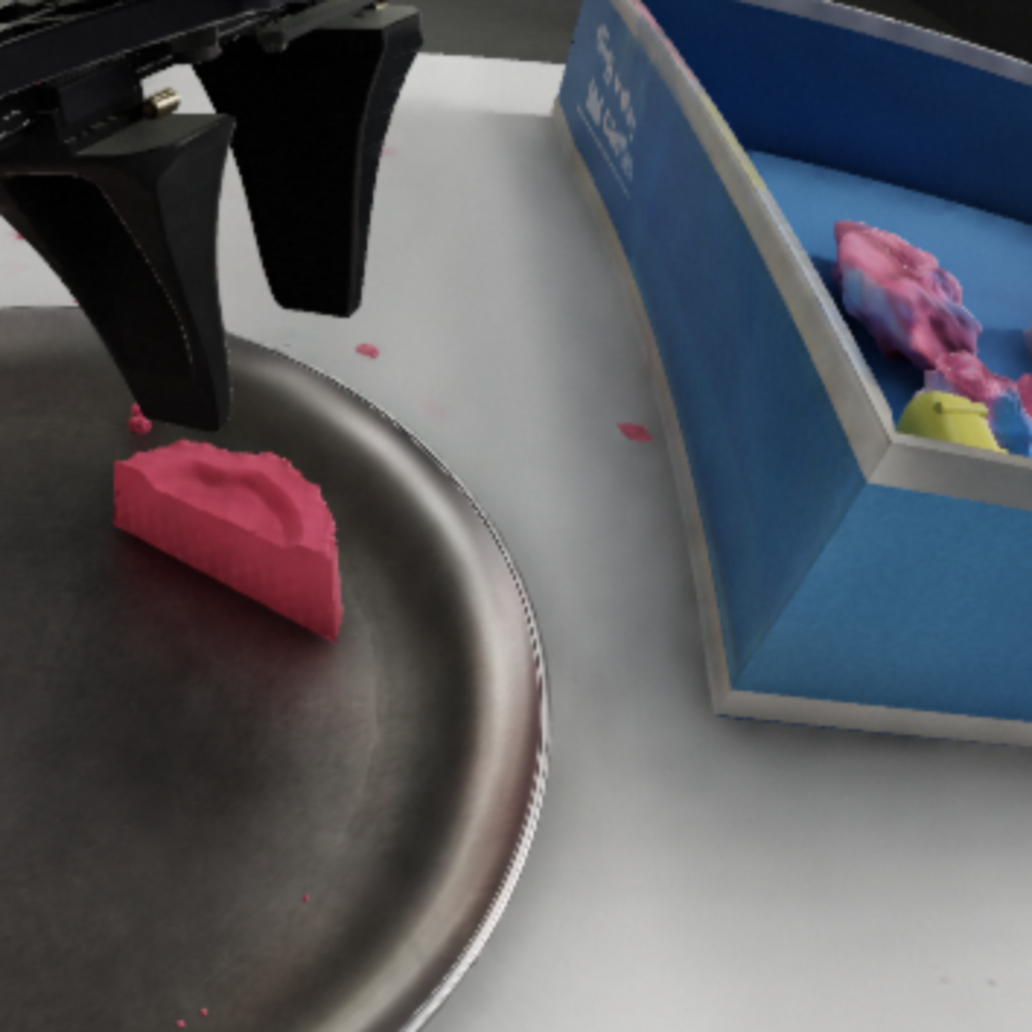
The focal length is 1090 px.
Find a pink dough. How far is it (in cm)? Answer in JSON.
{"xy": [202, 517], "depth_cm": 25.2}
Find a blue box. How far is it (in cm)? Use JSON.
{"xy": [954, 596], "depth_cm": 21.8}
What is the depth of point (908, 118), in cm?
48.9
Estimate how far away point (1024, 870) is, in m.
0.235
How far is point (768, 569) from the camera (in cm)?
23.7
